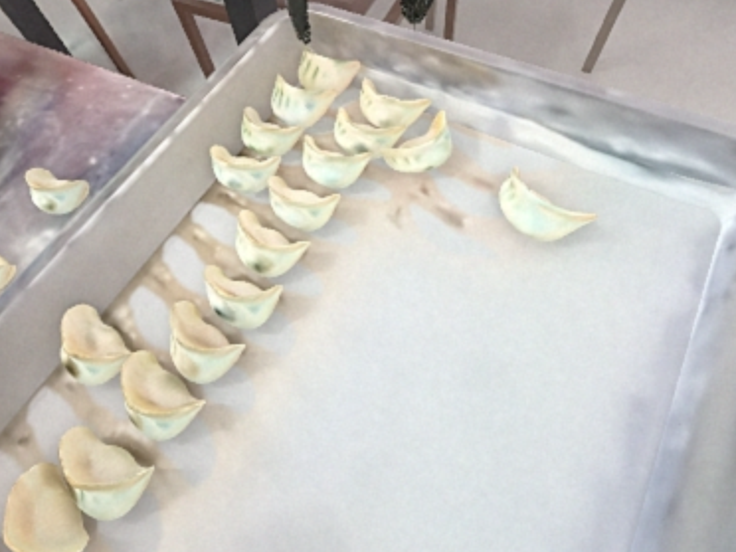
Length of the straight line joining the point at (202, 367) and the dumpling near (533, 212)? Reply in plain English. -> ~204mm
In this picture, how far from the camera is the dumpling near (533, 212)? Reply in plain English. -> The depth is 290mm.
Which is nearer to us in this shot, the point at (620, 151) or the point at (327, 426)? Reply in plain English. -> Looks like the point at (327, 426).
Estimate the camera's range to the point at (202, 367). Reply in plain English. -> I'd say 259mm.
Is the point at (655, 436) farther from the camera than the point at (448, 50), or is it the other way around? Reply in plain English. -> The more distant is the point at (448, 50).
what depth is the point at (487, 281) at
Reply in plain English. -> Around 299mm.
